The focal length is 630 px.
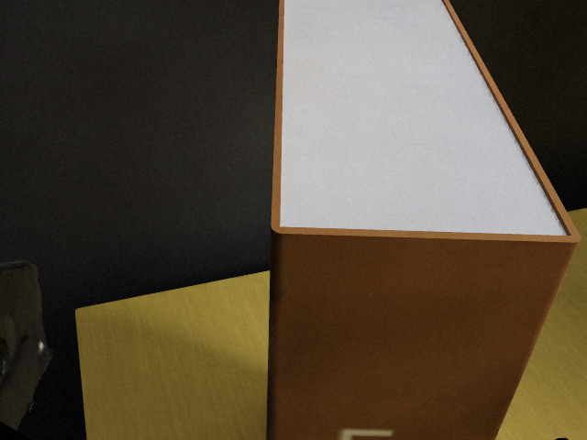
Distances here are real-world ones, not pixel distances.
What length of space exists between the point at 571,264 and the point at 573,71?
0.163 m

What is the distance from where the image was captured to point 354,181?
0.093 metres

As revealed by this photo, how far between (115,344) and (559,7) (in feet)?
1.305

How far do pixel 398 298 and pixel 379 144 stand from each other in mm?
26

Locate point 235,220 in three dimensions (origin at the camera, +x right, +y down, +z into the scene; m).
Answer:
(-0.044, 0.000, 0.479)

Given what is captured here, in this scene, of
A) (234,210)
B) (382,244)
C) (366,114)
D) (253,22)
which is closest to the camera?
(382,244)

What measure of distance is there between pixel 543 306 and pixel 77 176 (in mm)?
362

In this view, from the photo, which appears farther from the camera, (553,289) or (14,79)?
(14,79)

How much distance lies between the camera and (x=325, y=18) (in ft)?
0.466

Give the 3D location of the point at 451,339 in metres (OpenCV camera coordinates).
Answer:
(0.024, 0.018, 0.094)

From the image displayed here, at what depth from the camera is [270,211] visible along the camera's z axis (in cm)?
48.5

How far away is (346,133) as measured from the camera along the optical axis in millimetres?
103

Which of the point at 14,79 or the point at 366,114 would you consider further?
the point at 14,79

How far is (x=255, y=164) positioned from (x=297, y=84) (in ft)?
1.097

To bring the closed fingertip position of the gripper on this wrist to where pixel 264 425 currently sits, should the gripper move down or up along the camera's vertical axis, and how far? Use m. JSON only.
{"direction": "down", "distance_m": 0.106}

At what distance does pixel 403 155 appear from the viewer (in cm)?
9.9

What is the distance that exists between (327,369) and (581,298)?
0.412m

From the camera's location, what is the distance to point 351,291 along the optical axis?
0.088 meters

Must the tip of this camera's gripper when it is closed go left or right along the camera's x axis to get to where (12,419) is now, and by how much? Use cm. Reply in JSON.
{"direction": "left", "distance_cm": 4.5}

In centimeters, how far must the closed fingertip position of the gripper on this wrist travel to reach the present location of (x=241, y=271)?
43.1

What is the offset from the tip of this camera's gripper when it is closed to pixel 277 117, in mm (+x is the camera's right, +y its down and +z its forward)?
(-10, -30, 10)

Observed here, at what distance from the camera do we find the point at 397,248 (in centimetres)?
8.3

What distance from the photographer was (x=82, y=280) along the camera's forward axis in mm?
469

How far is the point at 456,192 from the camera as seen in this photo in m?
0.091

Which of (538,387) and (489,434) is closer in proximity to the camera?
(489,434)

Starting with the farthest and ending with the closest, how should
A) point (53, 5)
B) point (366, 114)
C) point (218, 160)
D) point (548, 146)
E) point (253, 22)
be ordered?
point (548, 146) → point (218, 160) → point (253, 22) → point (53, 5) → point (366, 114)

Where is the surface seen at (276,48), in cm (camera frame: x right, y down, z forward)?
(-1.1, -10.7, 39.0)
